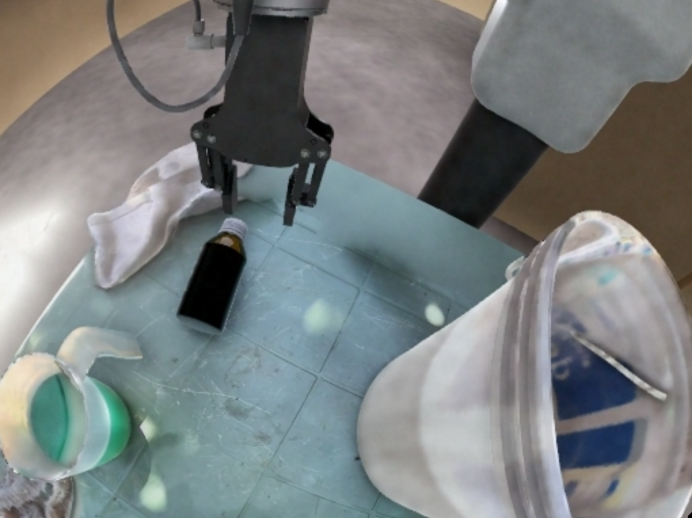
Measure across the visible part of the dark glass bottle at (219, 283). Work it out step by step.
True size ≈ 4.7 cm
Opposite edges: (191, 273), (237, 290)
Size in pixels = √((237 - 191)² + (290 - 273)²) = 49 px
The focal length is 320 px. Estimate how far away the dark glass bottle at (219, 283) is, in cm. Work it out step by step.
Depth = focal length × true size / size in pixels = 320 × 4.7 / 49 = 30.7 cm
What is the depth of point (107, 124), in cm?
147.0
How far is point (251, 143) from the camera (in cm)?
18.9
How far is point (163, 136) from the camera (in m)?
1.465
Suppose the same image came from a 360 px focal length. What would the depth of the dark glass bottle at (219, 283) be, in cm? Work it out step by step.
Depth = focal length × true size / size in pixels = 360 × 4.7 / 49 = 34.5 cm
